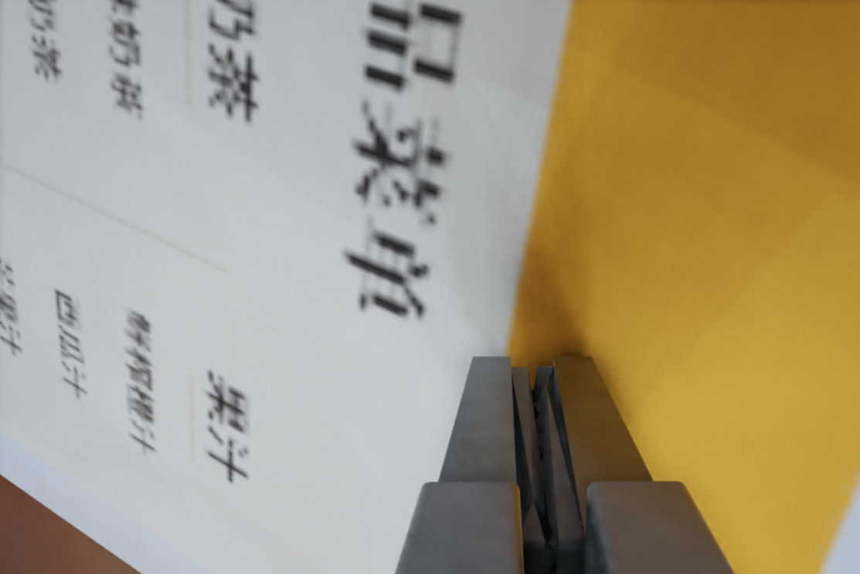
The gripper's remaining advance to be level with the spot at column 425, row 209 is 1.5 centimeters.
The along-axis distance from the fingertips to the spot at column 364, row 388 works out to 2.2 centimeters.
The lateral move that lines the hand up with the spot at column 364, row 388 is 2.3 centimeters to the left.
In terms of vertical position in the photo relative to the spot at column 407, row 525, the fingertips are further up.
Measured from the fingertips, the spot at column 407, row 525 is 3.6 centimeters away.
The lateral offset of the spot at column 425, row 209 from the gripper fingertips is 1.3 centimeters to the left.
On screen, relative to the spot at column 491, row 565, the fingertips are higher.
